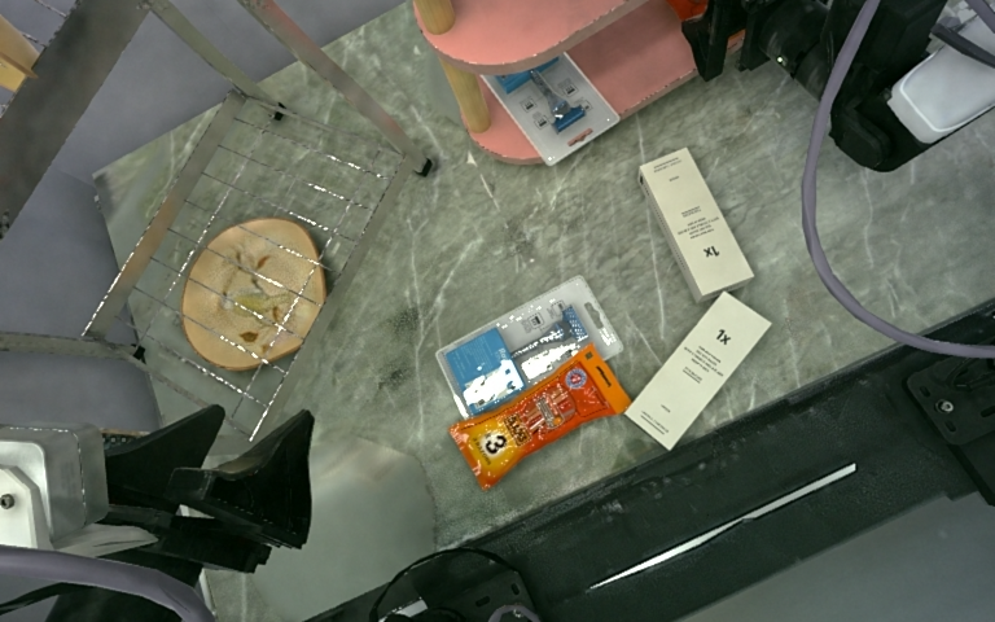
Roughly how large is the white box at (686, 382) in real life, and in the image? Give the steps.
Physical size: about 16.6 cm
Opposite edges: (645, 433), (748, 307)
Apparent size = sqrt((748 - 645)^2 + (433 - 307)^2) = 163 px
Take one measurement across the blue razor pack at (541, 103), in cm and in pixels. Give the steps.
Physical size: about 10.2 cm
Opposite edges: (515, 124), (582, 73)
Apparent size = sqrt((582 - 515)^2 + (124 - 73)^2) = 84 px
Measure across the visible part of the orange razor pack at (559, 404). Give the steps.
Physical size: about 18.4 cm
Opposite edges: (467, 460), (612, 373)
Apparent size = sqrt((612 - 467)^2 + (460 - 373)^2) = 169 px
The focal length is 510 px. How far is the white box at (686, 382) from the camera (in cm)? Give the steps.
Depth = focal length * physical size / apparent size = 510 * 16.6 / 163 = 51.9 cm
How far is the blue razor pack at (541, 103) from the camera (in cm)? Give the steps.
Depth = focal length * physical size / apparent size = 510 * 10.2 / 84 = 61.9 cm
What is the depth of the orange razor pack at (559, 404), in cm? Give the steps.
Depth = focal length * physical size / apparent size = 510 * 18.4 / 169 = 55.5 cm
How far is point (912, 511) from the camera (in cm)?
47.9
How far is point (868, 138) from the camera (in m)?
0.422
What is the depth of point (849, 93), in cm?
44.8
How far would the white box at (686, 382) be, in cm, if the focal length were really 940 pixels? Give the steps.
Depth = focal length * physical size / apparent size = 940 * 16.6 / 163 = 95.7 cm
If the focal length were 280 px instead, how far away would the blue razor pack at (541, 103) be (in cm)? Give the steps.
Depth = focal length * physical size / apparent size = 280 * 10.2 / 84 = 34.0 cm
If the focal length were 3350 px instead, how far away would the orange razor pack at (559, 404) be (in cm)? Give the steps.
Depth = focal length * physical size / apparent size = 3350 * 18.4 / 169 = 364.7 cm
